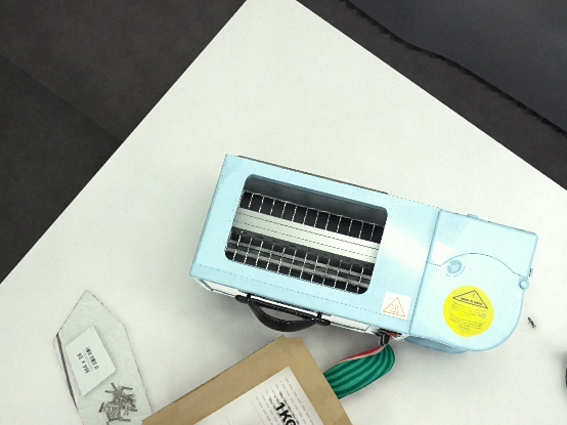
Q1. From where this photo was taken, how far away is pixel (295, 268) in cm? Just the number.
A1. 115

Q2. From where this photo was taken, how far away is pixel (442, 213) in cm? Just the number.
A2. 101

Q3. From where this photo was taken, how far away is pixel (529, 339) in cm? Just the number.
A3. 117

